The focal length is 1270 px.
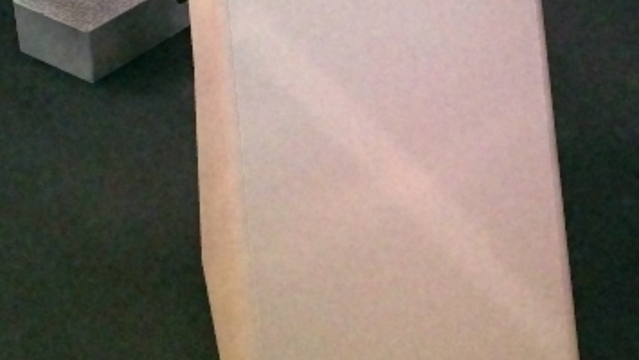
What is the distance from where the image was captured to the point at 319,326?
270mm

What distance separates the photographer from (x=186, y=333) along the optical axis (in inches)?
13.78

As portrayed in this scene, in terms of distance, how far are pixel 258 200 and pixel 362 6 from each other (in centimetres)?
4.6

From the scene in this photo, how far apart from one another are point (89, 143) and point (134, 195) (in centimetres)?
3.3

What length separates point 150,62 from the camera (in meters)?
0.460

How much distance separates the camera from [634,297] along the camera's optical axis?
361mm

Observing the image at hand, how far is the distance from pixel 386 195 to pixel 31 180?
0.554 feet

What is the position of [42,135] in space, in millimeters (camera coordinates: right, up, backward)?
(-90, 15, -423)

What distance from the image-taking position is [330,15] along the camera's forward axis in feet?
0.872

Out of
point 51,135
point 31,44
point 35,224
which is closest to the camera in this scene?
point 35,224

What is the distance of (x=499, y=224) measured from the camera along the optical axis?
27.5cm

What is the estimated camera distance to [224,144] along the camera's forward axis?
26.8 cm

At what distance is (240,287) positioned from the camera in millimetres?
268

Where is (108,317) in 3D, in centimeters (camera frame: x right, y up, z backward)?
(-5.7, -3.7, -35.5)

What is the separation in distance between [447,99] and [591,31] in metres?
0.226

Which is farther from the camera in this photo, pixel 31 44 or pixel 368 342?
pixel 31 44

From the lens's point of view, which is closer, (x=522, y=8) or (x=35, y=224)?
(x=522, y=8)
